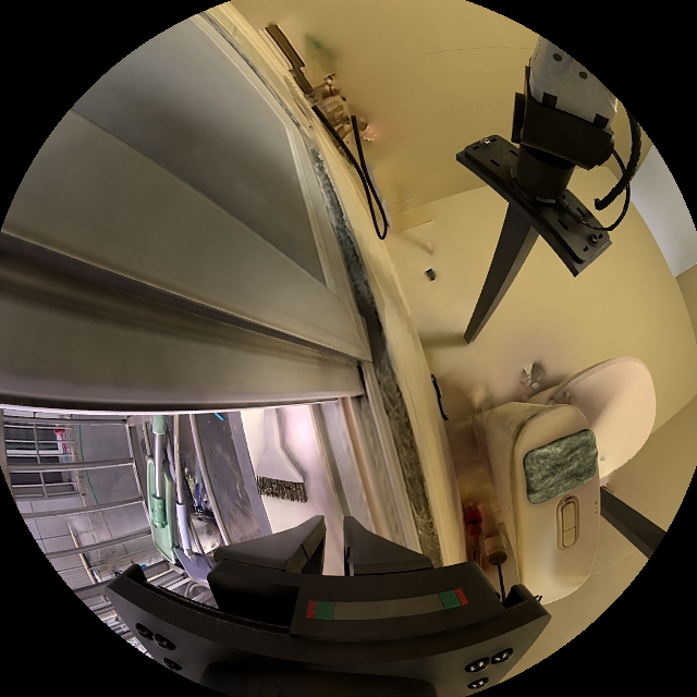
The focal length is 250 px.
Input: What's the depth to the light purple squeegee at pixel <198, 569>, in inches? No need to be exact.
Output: The light purple squeegee at pixel <198, 569> is at a depth of 12 in.
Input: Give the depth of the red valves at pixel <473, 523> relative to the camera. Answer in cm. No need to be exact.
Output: The red valves at pixel <473, 523> sits 82 cm from the camera.
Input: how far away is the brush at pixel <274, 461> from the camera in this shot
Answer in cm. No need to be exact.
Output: In this image, the depth of the brush at pixel <274, 461> is roughly 28 cm.
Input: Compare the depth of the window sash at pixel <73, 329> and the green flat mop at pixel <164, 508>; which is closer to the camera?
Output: When the window sash at pixel <73, 329> and the green flat mop at pixel <164, 508> are compared by distance to the camera, the closer is the window sash.
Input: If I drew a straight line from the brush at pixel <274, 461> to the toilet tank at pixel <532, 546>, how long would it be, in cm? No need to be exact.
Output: As the crow flies, the brush at pixel <274, 461> to the toilet tank at pixel <532, 546> is 42 cm.
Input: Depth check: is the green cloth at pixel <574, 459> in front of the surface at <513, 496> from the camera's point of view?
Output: yes
